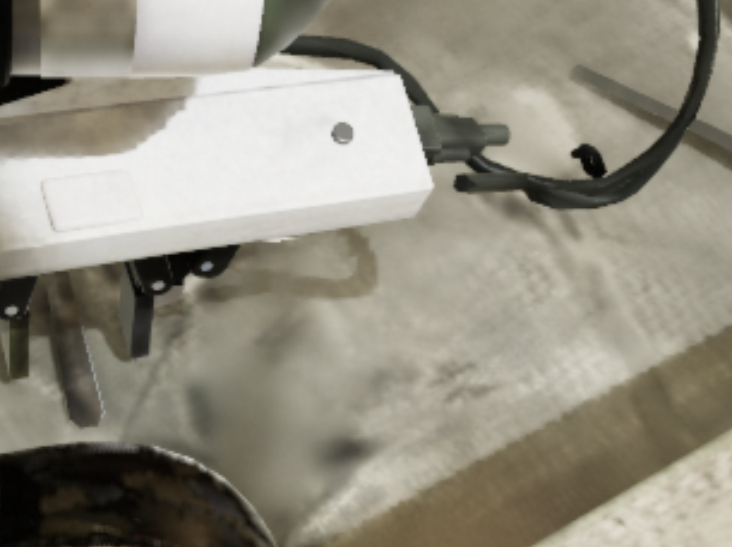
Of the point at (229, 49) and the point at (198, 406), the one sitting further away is the point at (198, 406).
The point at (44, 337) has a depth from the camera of 0.601 m.
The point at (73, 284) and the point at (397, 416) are 0.140 m apart.
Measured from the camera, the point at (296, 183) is 0.415 m away.
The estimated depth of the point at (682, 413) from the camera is 0.628 m.
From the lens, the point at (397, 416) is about 0.605 m away.
